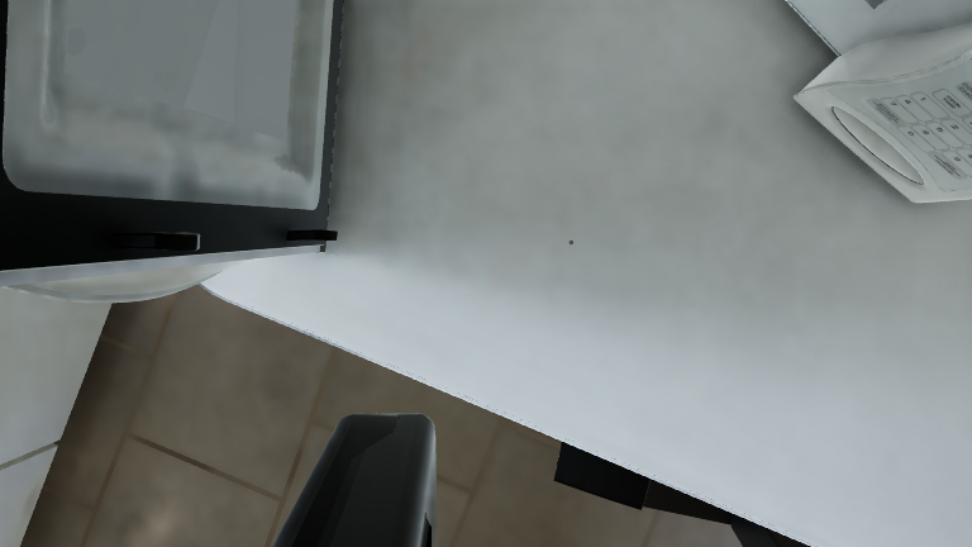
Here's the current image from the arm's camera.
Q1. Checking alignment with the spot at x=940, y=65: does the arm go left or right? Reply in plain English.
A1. The spot at x=940, y=65 lies to the gripper's right.

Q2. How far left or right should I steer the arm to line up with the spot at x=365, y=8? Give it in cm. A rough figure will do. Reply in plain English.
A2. The lateral shift required before the jaws line up with the spot at x=365, y=8 is 7 cm left.

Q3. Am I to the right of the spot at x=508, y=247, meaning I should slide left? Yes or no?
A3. no

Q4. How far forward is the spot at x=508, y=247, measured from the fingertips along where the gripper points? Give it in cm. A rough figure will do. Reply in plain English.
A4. Moving straight along its axis, the tool tip reaches the level of the spot at x=508, y=247 after 38 cm.

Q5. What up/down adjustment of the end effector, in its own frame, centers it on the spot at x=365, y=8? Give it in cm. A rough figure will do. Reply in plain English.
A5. The TCP, moving up or down in the gripper frame to center on the spot at x=365, y=8, needs to go 12 cm up.

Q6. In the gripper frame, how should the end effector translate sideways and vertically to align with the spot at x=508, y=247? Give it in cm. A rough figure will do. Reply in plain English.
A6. Aligning the claw with the spot at x=508, y=247 in the end effector's frame takes 3 cm right and 3 cm down.

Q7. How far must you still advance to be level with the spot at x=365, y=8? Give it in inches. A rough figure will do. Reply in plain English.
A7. The forward offset of the spot at x=365, y=8 from the gripper's fingertips along the gripper's axis is 16 in.

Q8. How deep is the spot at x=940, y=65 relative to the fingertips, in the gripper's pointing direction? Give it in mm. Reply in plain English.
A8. Along the gripper's pointing direction, the spot at x=940, y=65 lies ahead of the fingertips by 216 mm.

